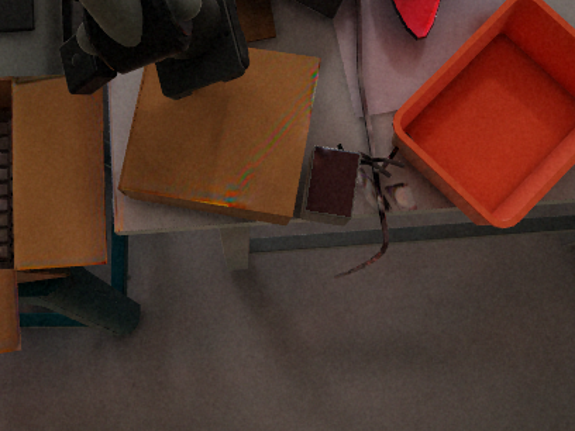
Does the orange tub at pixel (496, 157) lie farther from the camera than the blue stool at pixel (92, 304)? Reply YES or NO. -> NO.
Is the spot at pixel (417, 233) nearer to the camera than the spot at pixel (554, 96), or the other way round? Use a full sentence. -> In the comparison between the spot at pixel (554, 96) and the spot at pixel (417, 233), the closer to the camera is the spot at pixel (554, 96).
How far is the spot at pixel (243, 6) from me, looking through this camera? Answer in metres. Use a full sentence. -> The estimated depth of the spot at pixel (243, 6) from the camera is 0.789 metres.
